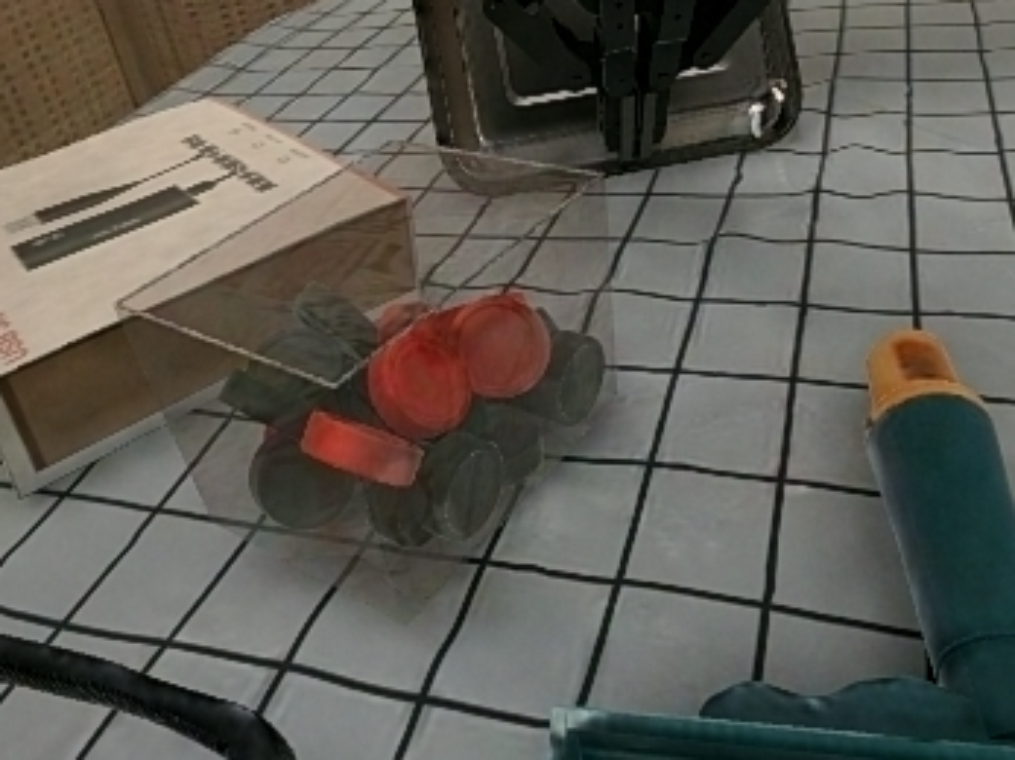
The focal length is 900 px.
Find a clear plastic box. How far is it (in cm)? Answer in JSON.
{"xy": [419, 390], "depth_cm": 21.3}
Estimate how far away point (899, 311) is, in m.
0.318
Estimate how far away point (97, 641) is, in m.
0.249
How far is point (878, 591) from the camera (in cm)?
22.7
